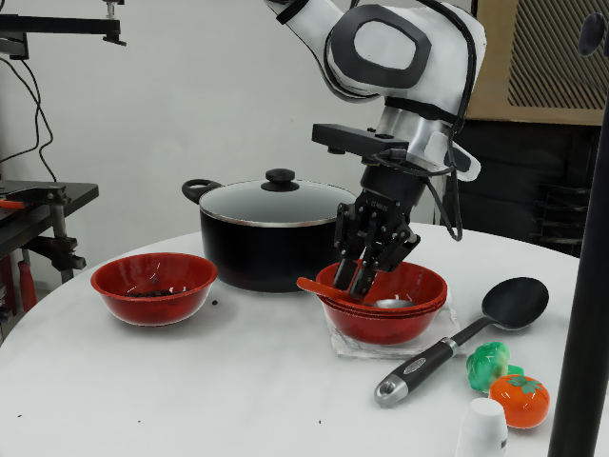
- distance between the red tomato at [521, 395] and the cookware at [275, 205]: 43.9 cm.
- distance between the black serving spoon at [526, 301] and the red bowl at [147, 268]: 52.7 cm.
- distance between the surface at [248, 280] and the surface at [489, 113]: 58.2 cm.
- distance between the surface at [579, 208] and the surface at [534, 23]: 37.8 cm.
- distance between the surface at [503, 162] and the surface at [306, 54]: 89.5 cm.
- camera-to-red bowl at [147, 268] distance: 90.7 cm.
